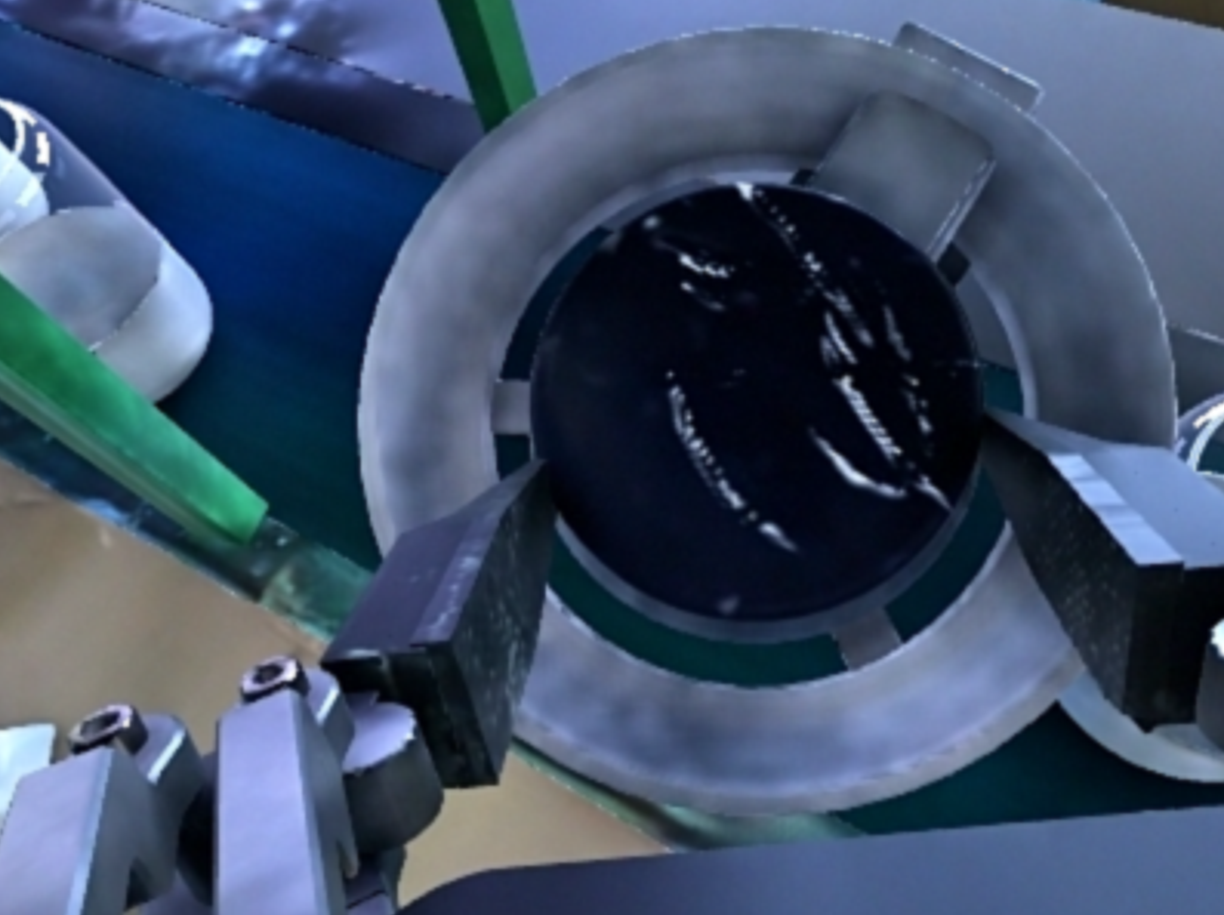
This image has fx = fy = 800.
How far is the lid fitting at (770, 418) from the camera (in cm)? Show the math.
Actual size ≈ 13.2 cm
Endpoints: (564, 80), (977, 757)
Size in the image = √((977 − 564)² + (757 − 80)²) = 793 px
Distance from the camera = focal length × actual size ÷ size in the image = 800 × 13.2 ÷ 793 = 13.3 cm
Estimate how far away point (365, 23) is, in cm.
86.2
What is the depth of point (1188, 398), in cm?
58.5
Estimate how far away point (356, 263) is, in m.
0.710
